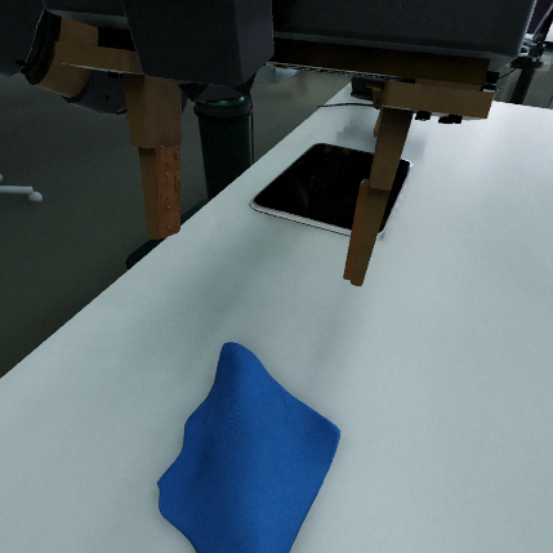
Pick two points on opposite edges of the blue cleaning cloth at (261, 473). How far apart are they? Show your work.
True span ≈ 8.1 cm
Endpoints: (184, 437), (314, 499)
Span in pixels = √((314 - 184)² + (499 - 437)²) = 144 px
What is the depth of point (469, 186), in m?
0.52
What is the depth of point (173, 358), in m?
0.26
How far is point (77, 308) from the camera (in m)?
1.26
